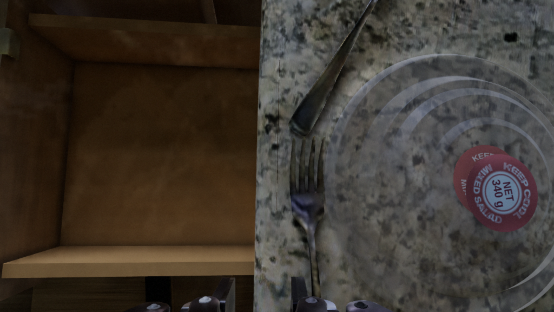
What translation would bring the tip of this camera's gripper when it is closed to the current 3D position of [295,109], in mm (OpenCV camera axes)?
(22, -114, 74)

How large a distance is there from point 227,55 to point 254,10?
85 millimetres

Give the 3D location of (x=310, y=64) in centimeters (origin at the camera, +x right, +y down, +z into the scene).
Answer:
(2.7, -7.4, 24.7)

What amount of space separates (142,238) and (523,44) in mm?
447

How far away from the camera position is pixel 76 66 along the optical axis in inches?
15.47

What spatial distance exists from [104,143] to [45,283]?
0.978 metres

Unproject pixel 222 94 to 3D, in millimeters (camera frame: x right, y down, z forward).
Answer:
(-73, -82, 406)

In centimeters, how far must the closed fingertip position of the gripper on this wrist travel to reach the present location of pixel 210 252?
19.3

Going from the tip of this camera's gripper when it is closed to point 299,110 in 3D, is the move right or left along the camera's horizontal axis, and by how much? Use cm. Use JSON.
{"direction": "right", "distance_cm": 2.5}

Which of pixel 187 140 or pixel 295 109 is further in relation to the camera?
pixel 187 140

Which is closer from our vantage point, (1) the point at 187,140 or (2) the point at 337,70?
(2) the point at 337,70

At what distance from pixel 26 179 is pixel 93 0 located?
22.1cm

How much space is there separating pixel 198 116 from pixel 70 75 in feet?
0.552

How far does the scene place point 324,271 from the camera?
231 millimetres

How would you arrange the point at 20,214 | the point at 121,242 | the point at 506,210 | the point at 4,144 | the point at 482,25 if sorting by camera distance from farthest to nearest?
the point at 121,242 > the point at 20,214 > the point at 4,144 > the point at 482,25 > the point at 506,210

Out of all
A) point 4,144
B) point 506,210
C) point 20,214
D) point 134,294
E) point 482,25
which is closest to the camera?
point 506,210

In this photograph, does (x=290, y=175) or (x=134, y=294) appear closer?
(x=290, y=175)

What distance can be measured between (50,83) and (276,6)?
28.2 centimetres

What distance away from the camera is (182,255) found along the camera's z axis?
325 millimetres

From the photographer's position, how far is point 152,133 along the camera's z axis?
39.3 centimetres

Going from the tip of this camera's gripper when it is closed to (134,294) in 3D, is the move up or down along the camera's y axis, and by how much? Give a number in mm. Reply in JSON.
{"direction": "down", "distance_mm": 405}

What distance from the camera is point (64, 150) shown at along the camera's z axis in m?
0.379

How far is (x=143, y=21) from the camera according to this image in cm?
32.0

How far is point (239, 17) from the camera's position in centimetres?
42.4

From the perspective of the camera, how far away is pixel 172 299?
1.071 meters

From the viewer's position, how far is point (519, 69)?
264 millimetres

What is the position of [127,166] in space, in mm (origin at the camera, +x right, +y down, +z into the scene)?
(-190, 13, 386)
